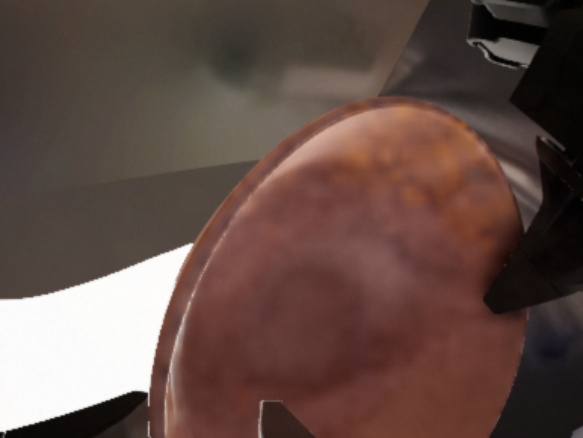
(1) whether the point at (x=544, y=175) is farther from the viewer than the point at (x=263, y=305)
True or false?
Solution: False
(2) Which is more close to camera, the point at (x=360, y=145) or the point at (x=304, y=322)?
Solution: point at (x=360, y=145)
(3) closer one? the point at (x=201, y=435) / the point at (x=262, y=355)
Solution: point at (x=201, y=435)
(4) How far off is the point at (x=375, y=302) from whoever took this picture? Give it in centimetres. Just the number.
Solution: 16
(5) In the actual world, the point at (x=263, y=305) is how far from the point at (x=544, y=175)? Give it in centimetres. Just the number.
Solution: 12
